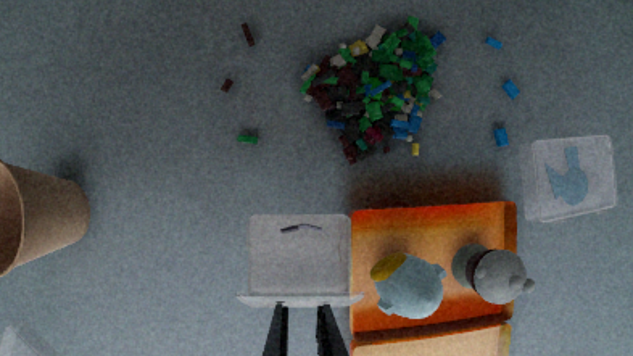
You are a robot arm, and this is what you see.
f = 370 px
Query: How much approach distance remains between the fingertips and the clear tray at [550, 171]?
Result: 3.7 cm.
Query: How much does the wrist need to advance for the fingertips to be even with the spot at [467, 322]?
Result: 4.4 cm.
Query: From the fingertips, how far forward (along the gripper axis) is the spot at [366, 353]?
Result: 4.9 cm.
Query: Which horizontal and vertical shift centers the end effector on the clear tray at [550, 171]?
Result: Right 18.7 cm, then up 8.4 cm.
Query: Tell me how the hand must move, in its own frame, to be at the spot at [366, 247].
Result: Right 4.6 cm, then up 2.9 cm, then forward 5.7 cm.
